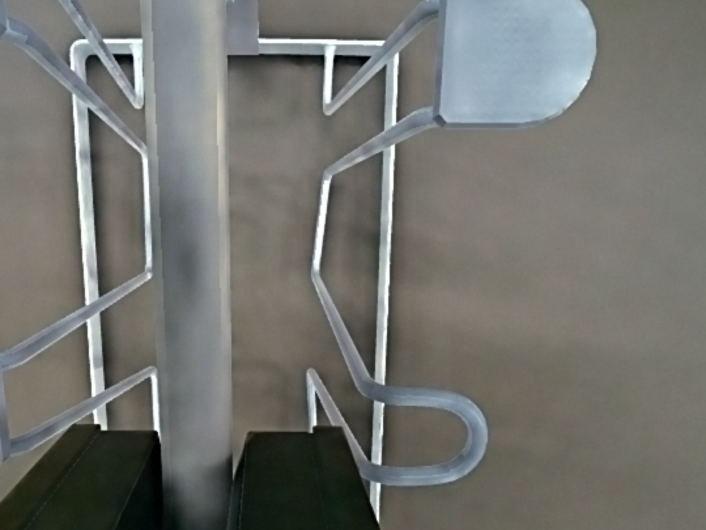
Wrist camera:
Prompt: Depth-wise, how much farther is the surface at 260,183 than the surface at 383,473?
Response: about 139 mm

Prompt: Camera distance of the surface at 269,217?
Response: about 243 mm

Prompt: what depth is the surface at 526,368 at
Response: about 271 mm

